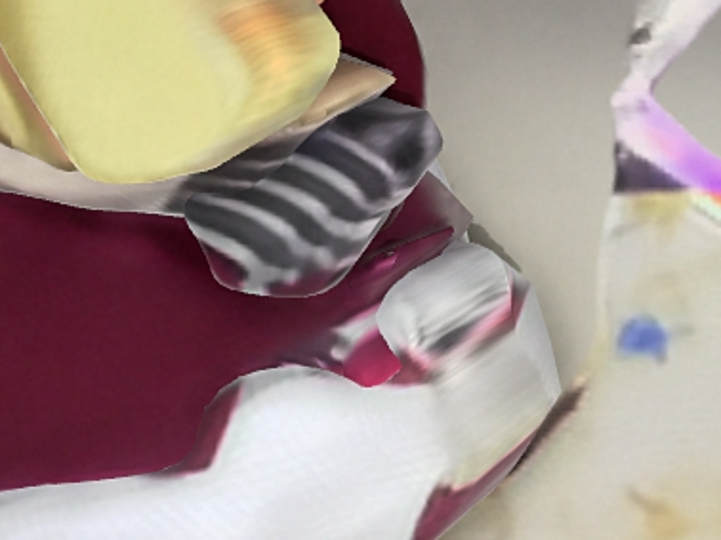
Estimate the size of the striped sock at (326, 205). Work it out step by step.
Real size ≈ 5.0 cm
Edge pixels: (211, 270), (442, 140)
Apparent size = √((442 − 211)² + (270 − 140)²) = 265 px
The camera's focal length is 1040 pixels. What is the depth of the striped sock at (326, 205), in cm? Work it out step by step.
Depth = focal length × real size / apparent size = 1040 × 5.0 / 265 = 19.6 cm
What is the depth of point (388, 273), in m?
0.214
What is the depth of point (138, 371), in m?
0.206
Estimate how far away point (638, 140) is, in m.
0.312
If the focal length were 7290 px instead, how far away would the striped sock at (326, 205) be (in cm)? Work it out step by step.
Depth = focal length × real size / apparent size = 7290 × 5.0 / 265 = 137.5 cm
